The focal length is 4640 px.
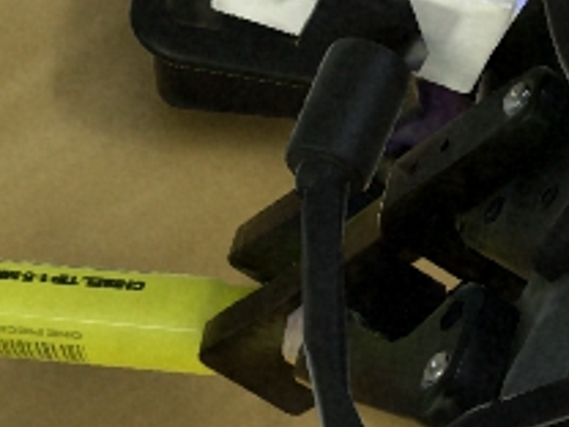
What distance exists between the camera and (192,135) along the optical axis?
908mm

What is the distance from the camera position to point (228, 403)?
34.22 inches

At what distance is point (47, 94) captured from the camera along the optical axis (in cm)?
91.5

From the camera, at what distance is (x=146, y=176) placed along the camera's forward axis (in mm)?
902

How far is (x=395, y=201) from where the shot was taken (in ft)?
2.392

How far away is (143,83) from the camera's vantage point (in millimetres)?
916

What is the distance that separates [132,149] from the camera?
906mm

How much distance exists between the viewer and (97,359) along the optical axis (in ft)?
2.641

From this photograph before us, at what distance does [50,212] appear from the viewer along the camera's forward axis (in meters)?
0.898

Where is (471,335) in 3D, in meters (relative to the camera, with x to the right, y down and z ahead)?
(0.028, 0.018, 0.692)
